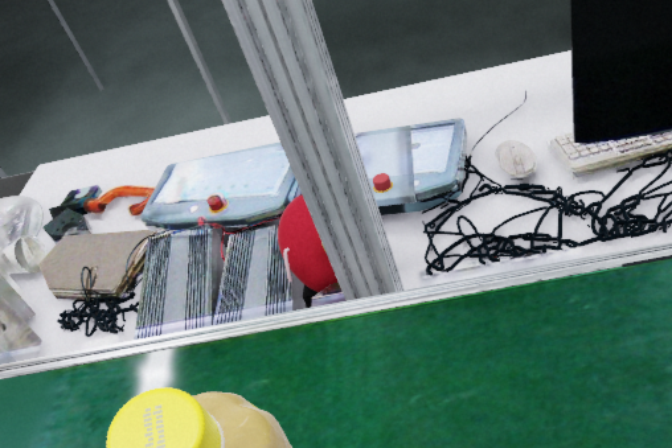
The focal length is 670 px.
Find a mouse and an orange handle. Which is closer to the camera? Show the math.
Mouse: at (512, 161), depth: about 119.2 cm
Orange handle: at (113, 192), depth: about 143.1 cm
Depths: 119.2 < 143.1
Closer: mouse
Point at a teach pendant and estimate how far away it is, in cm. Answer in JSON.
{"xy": [266, 194], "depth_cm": 113.7}
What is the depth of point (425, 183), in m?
1.15
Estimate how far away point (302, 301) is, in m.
1.06
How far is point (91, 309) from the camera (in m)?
1.18
